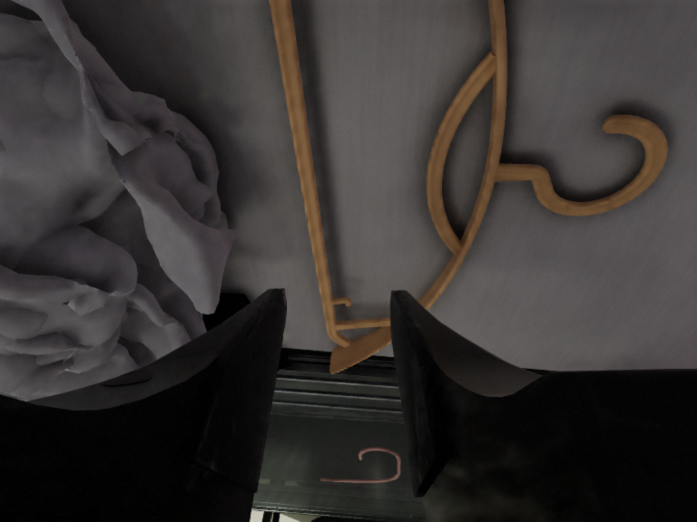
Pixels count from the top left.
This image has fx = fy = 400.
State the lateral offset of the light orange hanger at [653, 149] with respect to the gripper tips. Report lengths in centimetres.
16.6 cm to the right, more or less.
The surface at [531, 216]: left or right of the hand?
Right!
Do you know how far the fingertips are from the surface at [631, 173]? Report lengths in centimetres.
The fingertips are 20.0 cm from the surface at [631, 173].
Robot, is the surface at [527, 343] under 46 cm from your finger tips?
yes
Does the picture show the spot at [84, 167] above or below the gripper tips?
In the picture, the spot at [84, 167] is above the gripper tips.
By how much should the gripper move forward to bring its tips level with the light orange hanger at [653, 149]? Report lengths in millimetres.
That'd be 94 mm.
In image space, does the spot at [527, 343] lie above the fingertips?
No.
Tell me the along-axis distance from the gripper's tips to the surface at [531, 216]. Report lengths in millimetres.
I'd say 99 mm.
